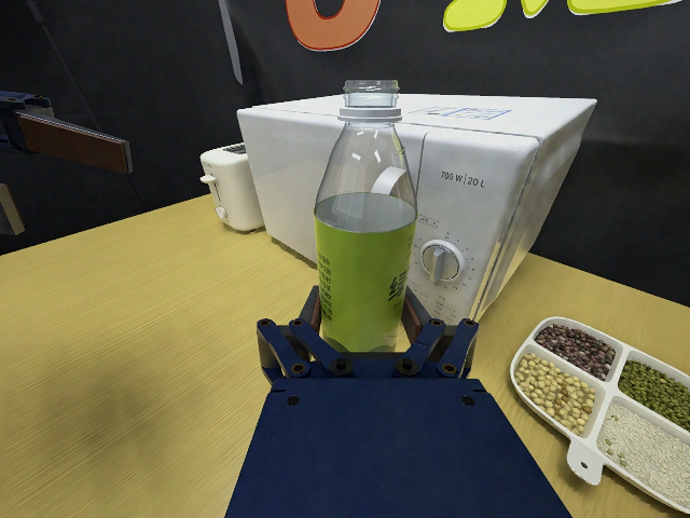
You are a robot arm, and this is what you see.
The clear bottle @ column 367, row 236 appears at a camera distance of 13.2 centimeters.
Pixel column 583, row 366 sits 29.6 centimeters from the camera.
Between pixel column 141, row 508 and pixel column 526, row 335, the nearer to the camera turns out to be pixel column 141, row 508.
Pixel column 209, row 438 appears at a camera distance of 26.2 centimeters.
